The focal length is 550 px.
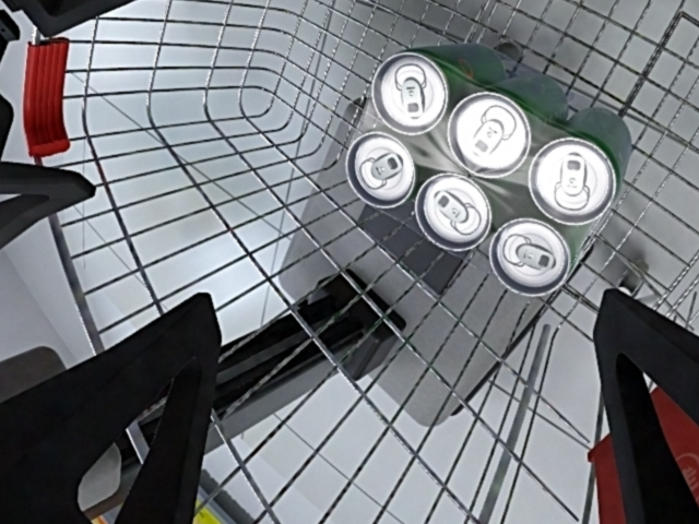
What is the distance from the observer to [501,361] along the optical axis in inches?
17.45

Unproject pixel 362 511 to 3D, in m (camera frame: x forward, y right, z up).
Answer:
(1.570, 0.030, -0.762)

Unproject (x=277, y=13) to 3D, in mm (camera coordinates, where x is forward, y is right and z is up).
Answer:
(1224, -178, 592)

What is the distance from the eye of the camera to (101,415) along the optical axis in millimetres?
73

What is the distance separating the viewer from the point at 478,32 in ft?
3.04

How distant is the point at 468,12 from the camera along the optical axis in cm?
92.6

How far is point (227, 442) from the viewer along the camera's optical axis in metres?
0.30

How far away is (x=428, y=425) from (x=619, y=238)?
1.626ft

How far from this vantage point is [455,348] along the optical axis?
36.04 inches

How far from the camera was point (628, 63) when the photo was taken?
30.35 inches

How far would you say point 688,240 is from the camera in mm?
788

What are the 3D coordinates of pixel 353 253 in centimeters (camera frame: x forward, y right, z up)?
(100.6, 0.7, 1.5)

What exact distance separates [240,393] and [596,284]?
0.64m

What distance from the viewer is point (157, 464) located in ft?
0.33
